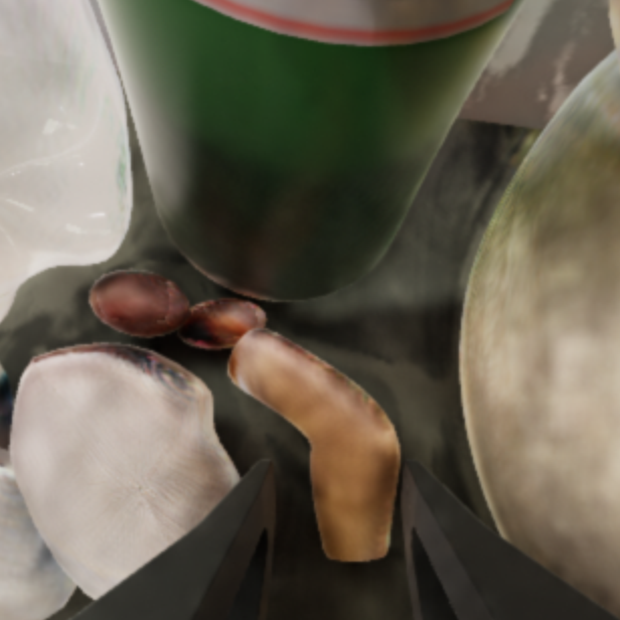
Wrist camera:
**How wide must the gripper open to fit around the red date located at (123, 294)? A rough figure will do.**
2 centimetres.

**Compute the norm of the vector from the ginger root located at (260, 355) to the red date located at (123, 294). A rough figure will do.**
3 centimetres.

